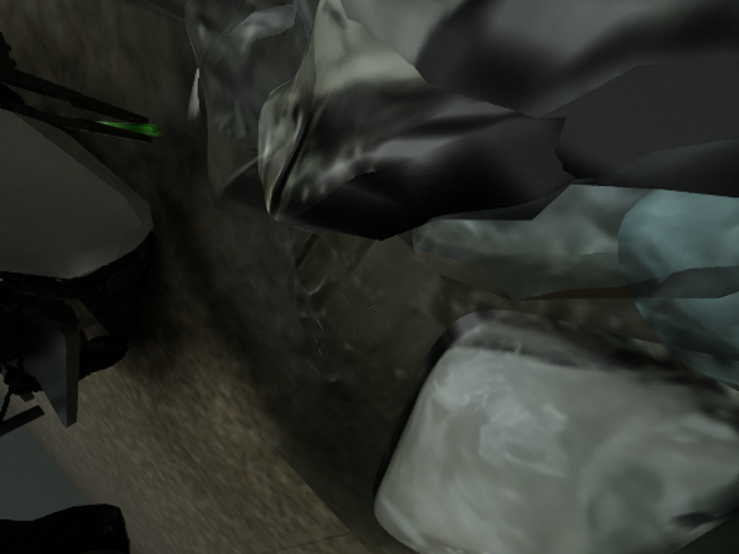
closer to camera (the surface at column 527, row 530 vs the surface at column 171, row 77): The surface at column 527, row 530.
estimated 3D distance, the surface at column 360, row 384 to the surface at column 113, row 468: 128 cm.
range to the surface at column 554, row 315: 18 cm.
